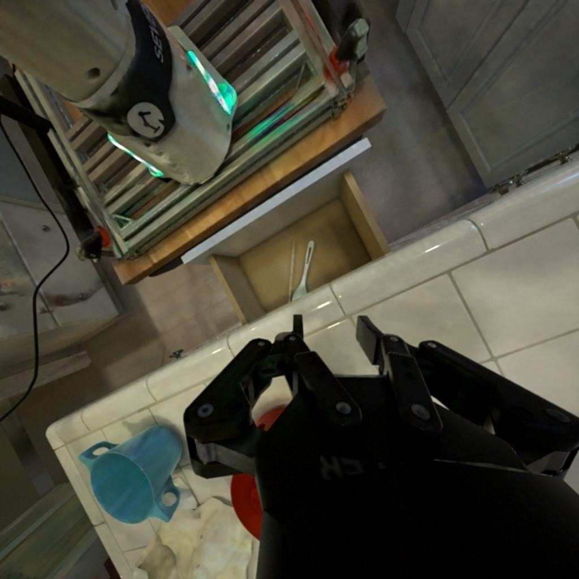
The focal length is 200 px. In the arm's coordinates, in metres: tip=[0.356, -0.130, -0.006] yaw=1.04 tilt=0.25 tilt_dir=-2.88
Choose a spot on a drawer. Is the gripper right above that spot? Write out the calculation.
Drawer: pixel (250, 242)
Going straight down, the gripper lands at: (328, 308)
Error right in the picture ≈ -0.160 m
Error up in the picture ≈ 0.099 m
Picture right, in the arm's axes = (cos(yaw), sin(yaw)) = (cos(1.04), sin(1.04)) = (0.506, 0.862)
Picture up, in the arm's axes = (-sin(yaw), cos(yaw)) = (-0.862, 0.506)
Move = error right × picture right + error up × picture up = -0.160 × (0.506, 0.862) + 0.099 × (-0.862, 0.506) = (-0.166, -0.088) m
New position = tip + move = (0.356, -0.130) + (-0.166, -0.088) = (0.190, -0.218) m
Distance to move = √((-0.166)² + (-0.088)²) = 0.188 m
Lined up (within 0.02 m)? 0.188 ≥ 0.02, so no
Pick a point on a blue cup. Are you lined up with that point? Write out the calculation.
Blue cup: pixel (129, 500)
Going straight down, the gripper lands at: (328, 308)
Error right in the picture ≈ -0.259 m
Error up in the picture ≈ -0.267 m
Picture right, in the arm's axes = (cos(yaw), sin(yaw)) = (cos(1.04), sin(1.04)) = (0.506, 0.862)
Picture up, in the arm's axes = (-sin(yaw), cos(yaw)) = (-0.862, 0.506)
Move = error right × picture right + error up × picture up = -0.259 × (0.506, 0.862) + (-0.267) × (-0.862, 0.506) = (0.099, -0.358) m
New position = tip + move = (0.356, -0.130) + (0.099, -0.358) = (0.455, -0.488) m
Distance to move = √(0.099² + (-0.358)²) = 0.371 m
Lined up (within 0.02 m)? 0.371 ≥ 0.02, so no
